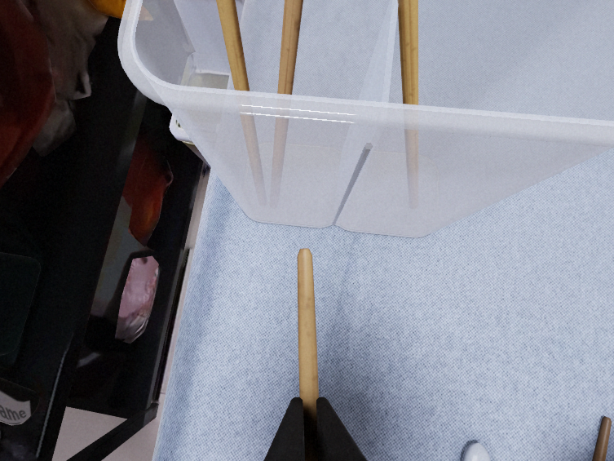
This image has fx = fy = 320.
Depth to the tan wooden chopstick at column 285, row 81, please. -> about 13.6 centimeters
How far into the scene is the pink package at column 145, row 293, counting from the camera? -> about 89.6 centimeters
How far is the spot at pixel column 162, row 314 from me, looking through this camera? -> about 92.7 centimeters
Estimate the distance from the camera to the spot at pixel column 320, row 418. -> about 8.2 centimeters
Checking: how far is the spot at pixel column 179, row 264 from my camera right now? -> about 98.8 centimeters
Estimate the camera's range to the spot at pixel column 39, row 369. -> about 52.5 centimeters
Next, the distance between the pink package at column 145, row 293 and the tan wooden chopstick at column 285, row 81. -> about 92.3 centimeters
